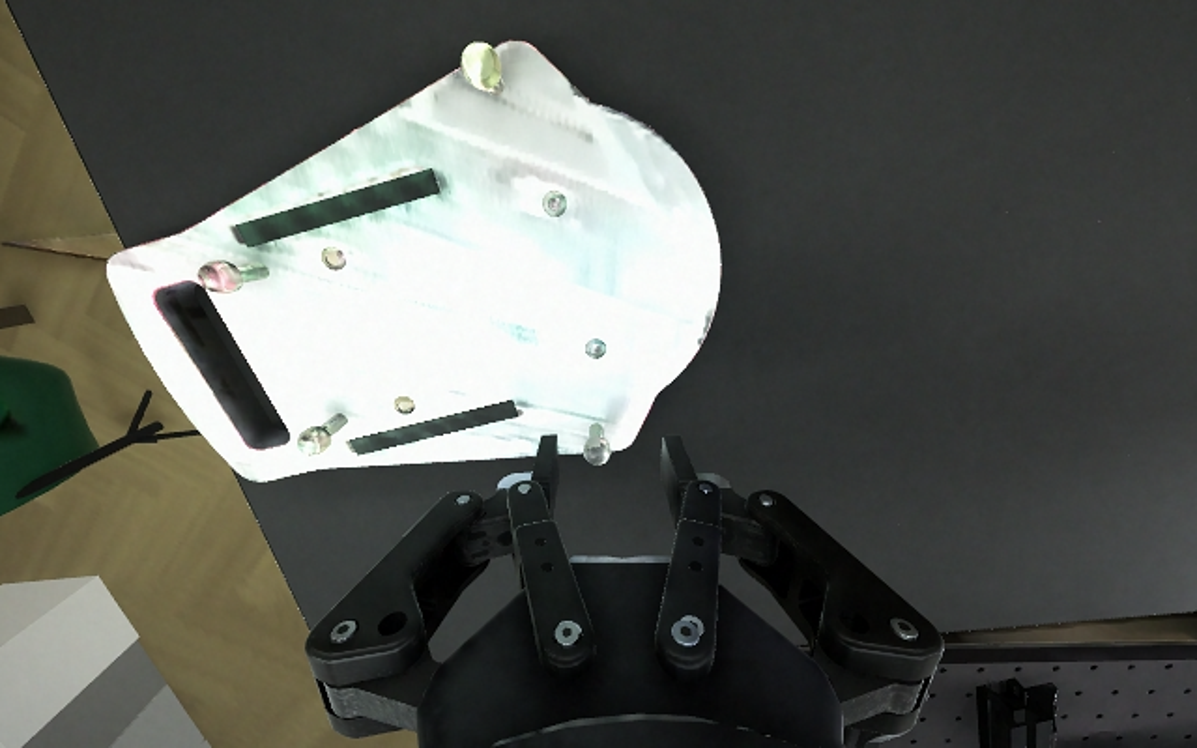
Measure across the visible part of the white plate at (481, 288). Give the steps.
Real size ≈ 27.7 cm
Edge pixels: (211, 445), (687, 164)
Size in pixels = √((687 − 211)² + (445 − 164)²) = 553 px
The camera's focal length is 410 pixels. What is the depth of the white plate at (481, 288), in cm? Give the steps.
Depth = focal length × real size ÷ size in pixels = 410 × 27.7 ÷ 553 = 20.5 cm
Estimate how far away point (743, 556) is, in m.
0.14
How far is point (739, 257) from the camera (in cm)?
21.3
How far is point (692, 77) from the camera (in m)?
0.18
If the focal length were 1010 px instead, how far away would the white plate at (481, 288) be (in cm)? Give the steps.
Depth = focal length × real size ÷ size in pixels = 1010 × 27.7 ÷ 553 = 50.6 cm
